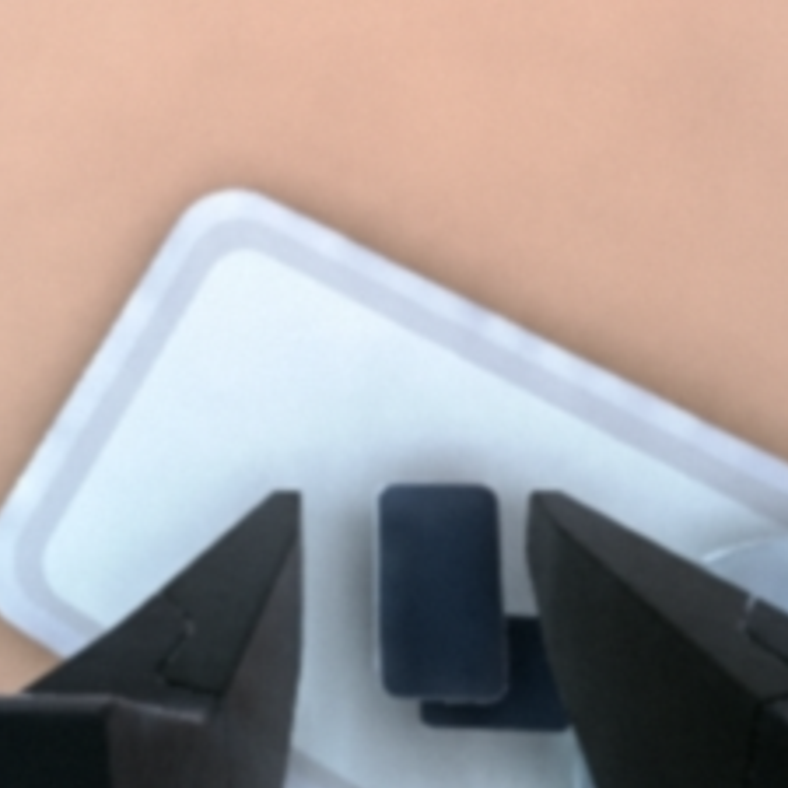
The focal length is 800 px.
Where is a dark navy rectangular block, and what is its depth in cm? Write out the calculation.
Location: (422, 646)
Opposite edges: (472, 484), (472, 731)
Apparent size = 731 - 484 = 247 px
True size ≈ 3.5 cm
Distance from the camera = focal length * true size / apparent size = 800 * 3.5 / 247 = 11.3 cm
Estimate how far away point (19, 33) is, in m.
0.16
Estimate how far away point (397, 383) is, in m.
0.13
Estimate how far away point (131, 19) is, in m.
0.16
